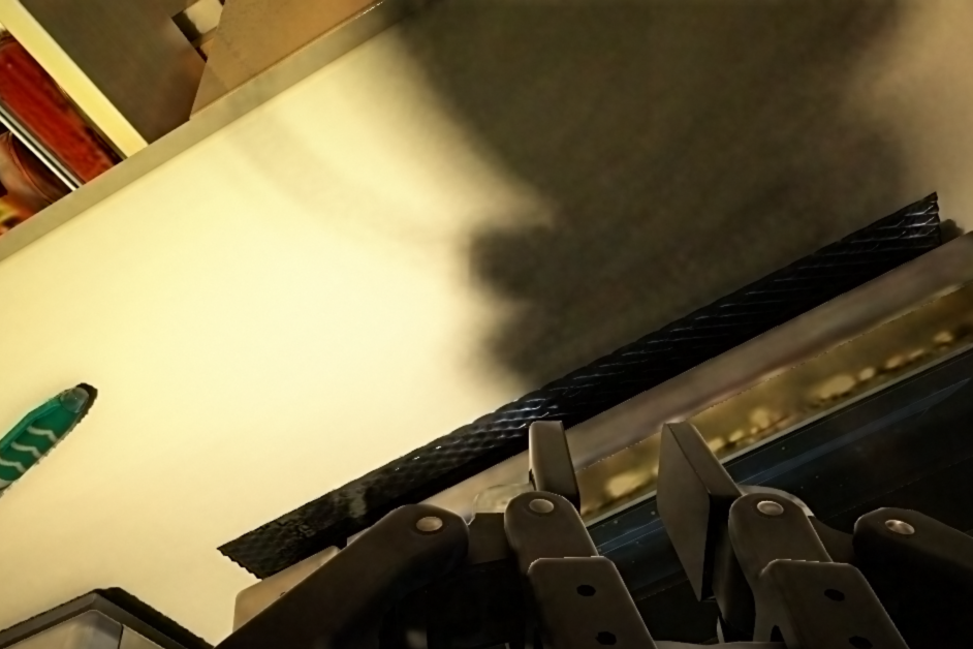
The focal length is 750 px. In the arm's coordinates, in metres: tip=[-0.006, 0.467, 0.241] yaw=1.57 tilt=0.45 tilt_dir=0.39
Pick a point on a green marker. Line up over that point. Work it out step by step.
Green marker: at (9, 464)
Where the gripper would land: (475, 135)
Gap right in the picture ≈ -0.221 m
Gap up in the picture ≈ -0.139 m
Picture right, in the arm's axes = (cos(yaw), sin(yaw)) = (cos(1.57), sin(1.57)) = (0.001, 1.000)
Picture up, in the arm's axes = (-sin(yaw), cos(yaw)) = (-1.000, 0.001)
Move = gap right · picture right + gap up · picture up = -0.221 · (0.001, 1.000) + (-0.139) · (-1.000, 0.001) = (0.139, -0.221) m
New position = tip + move = (-0.006, 0.467) + (0.139, -0.221) = (0.133, 0.246) m
Distance to move = √(0.139² + (-0.221)²) = 0.261 m
Already lined up (within 0.02 m)? 0.261 ≥ 0.02, so no
